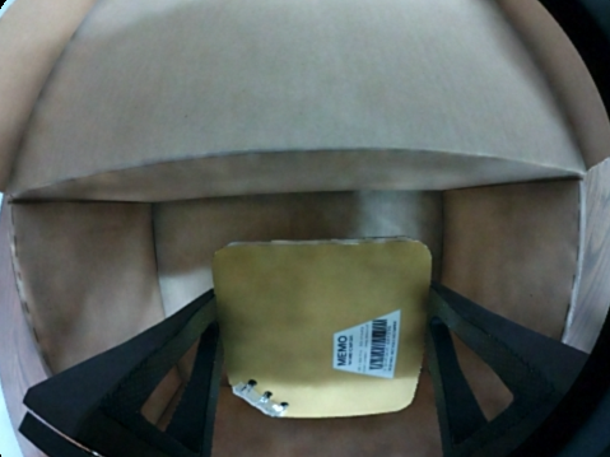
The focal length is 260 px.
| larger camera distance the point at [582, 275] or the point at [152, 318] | The point at [582, 275]. |
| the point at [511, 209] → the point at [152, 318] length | 7.7 inches. |
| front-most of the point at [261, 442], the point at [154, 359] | The point at [154, 359]. |
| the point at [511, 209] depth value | 3.4 inches. |
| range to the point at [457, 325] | 2.6 inches. |
